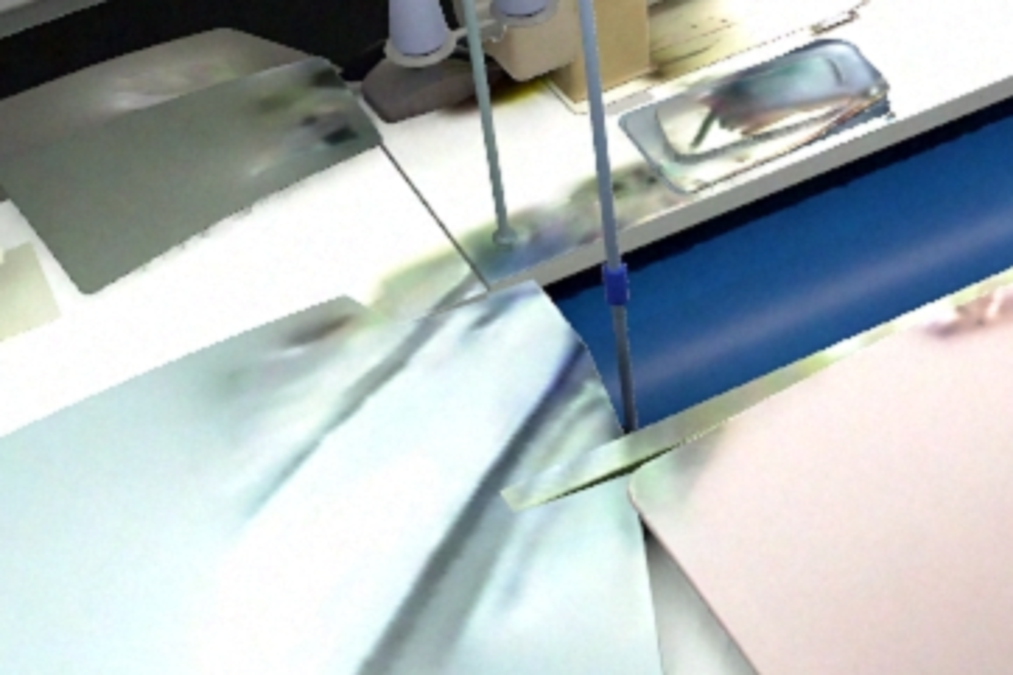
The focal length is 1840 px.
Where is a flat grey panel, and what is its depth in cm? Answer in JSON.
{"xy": [107, 217], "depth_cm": 250.3}
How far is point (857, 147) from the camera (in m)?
2.41
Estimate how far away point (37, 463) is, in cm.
215.2
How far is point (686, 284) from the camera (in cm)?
245.3
